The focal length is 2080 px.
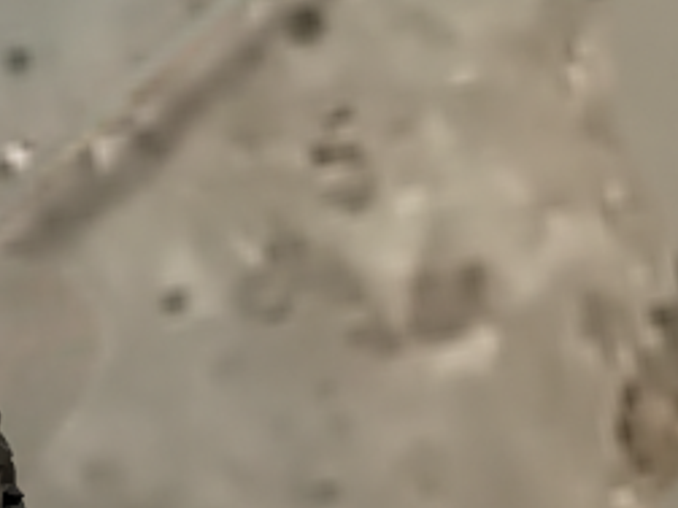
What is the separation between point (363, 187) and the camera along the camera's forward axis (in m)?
0.339

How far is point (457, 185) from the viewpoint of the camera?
338 mm

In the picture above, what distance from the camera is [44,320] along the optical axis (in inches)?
13.33

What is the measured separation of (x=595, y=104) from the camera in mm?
338

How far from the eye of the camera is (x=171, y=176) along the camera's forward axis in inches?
13.41

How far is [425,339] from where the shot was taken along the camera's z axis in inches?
13.17

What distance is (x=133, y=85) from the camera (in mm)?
343

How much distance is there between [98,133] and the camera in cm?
34.2

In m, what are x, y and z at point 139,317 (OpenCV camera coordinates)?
(-0.032, 0.010, 0.338)

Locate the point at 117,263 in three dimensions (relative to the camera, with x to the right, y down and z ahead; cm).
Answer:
(-3.6, 0.2, 33.9)

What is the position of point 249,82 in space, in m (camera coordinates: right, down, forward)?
(-0.015, -0.028, 0.342)

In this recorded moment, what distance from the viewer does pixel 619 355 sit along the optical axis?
0.332 meters
